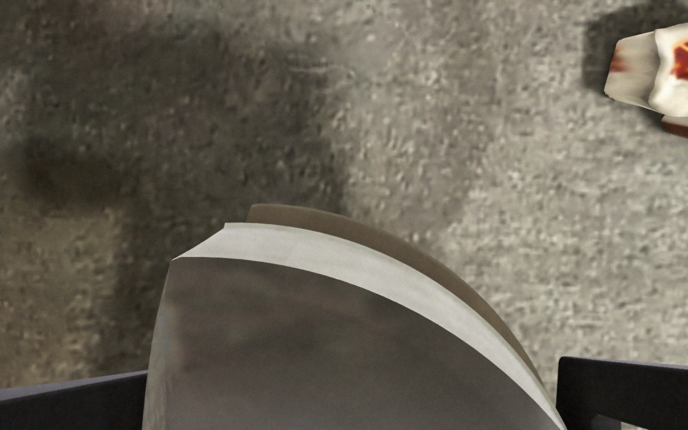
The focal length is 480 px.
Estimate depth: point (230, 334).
7.3 cm
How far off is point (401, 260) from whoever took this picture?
11.1 cm
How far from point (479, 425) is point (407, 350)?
1.6 cm
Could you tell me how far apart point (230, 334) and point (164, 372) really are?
1.4 cm
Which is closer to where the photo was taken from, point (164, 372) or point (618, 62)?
point (164, 372)
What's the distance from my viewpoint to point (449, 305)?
8.3 cm
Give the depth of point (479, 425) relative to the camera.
7.0 cm
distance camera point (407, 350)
6.8 cm
